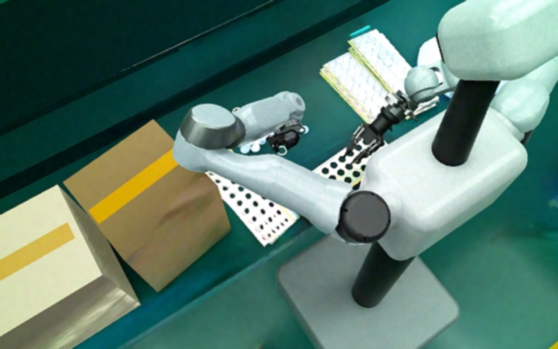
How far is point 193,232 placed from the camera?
120.7cm

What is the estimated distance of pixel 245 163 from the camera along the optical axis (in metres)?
0.87

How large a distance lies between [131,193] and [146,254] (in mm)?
154

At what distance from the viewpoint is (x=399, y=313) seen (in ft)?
6.06

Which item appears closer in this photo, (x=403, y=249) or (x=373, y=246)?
(x=403, y=249)

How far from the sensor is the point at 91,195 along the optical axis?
1.12 meters

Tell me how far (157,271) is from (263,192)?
1.631 ft

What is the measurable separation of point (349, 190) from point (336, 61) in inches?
35.54

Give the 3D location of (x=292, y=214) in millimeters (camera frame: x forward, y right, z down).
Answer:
(1405, 42, 122)

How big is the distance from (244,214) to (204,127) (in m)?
0.61

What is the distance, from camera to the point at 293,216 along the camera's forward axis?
1.40 m

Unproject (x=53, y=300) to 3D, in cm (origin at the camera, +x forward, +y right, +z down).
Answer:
(100.0, -49.3, 27.6)

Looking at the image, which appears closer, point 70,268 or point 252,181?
point 252,181

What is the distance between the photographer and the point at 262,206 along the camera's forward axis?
1.42m

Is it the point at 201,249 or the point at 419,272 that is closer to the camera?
the point at 201,249

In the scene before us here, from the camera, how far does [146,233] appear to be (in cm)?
106.9

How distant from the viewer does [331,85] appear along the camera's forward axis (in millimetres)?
1640
